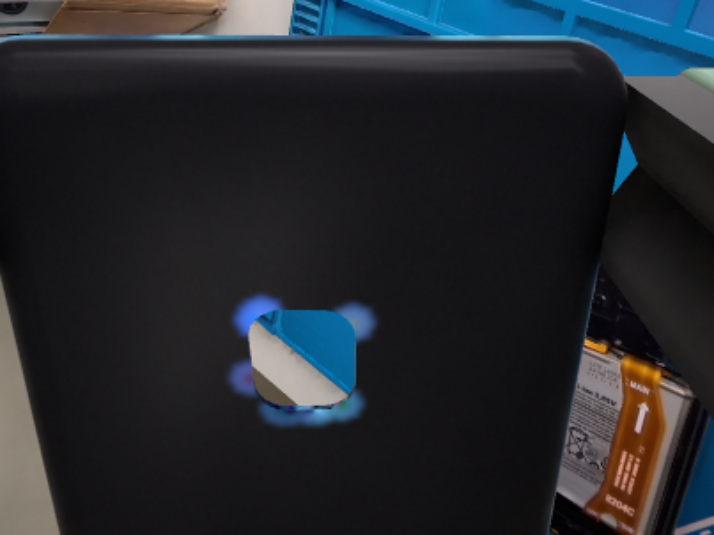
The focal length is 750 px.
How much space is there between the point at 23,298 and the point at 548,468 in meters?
0.071

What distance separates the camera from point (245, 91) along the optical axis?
0.077 meters

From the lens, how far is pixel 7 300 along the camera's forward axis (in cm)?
8.8

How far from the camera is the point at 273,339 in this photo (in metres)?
0.534

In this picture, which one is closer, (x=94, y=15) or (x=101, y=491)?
(x=101, y=491)

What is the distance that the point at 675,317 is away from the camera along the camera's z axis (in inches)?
2.88

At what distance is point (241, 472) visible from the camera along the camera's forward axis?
0.329 ft

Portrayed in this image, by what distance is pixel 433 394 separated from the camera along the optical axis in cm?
9.6

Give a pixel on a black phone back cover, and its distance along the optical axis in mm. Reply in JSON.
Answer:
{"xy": [167, 197], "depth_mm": 81}

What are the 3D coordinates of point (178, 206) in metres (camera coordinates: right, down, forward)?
(-0.020, -0.007, 0.082)

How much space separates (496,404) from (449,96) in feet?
0.134

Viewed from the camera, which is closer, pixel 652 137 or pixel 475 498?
pixel 652 137

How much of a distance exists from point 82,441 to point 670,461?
0.289 m

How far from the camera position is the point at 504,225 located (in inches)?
3.35

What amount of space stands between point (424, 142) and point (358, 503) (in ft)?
0.171

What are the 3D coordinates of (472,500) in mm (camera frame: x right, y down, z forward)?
(16, 32, 104)

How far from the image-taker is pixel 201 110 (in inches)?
3.04

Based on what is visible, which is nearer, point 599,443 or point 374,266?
point 374,266
